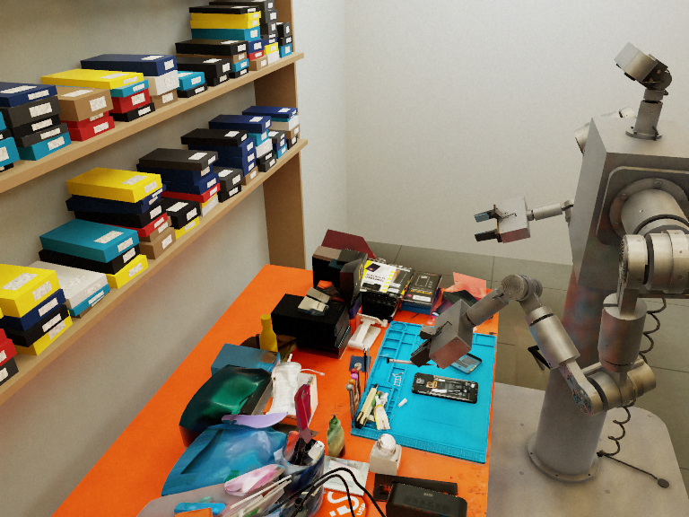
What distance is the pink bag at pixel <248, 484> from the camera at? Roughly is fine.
Somewhere near 1.0 metres.
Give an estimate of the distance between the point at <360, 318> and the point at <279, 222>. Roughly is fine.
That's roughly 0.9 metres.
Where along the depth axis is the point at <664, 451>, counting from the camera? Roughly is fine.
It's about 1.6 metres away.
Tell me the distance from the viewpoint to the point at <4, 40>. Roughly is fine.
About 1.0 metres.
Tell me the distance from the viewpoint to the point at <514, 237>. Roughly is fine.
I'd say 1.7 metres.
